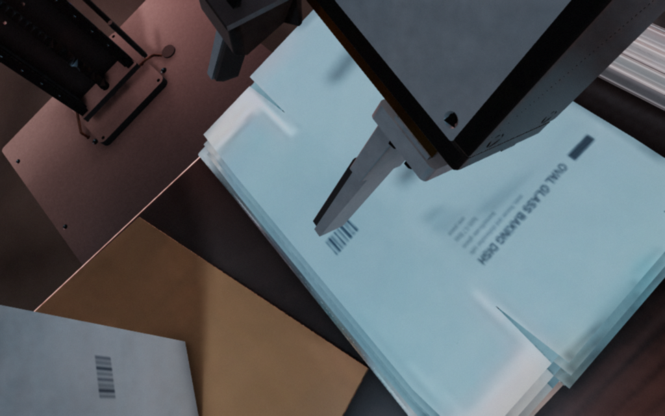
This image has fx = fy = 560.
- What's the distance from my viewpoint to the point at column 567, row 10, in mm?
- 113 mm
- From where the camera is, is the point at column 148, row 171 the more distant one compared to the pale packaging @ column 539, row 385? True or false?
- true
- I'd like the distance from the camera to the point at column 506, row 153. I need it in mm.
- 370 mm
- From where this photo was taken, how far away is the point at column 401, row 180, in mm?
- 387 mm
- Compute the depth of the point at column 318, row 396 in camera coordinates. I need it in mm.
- 373 mm
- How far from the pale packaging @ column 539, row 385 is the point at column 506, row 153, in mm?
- 145 mm
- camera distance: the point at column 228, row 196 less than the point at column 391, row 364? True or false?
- false
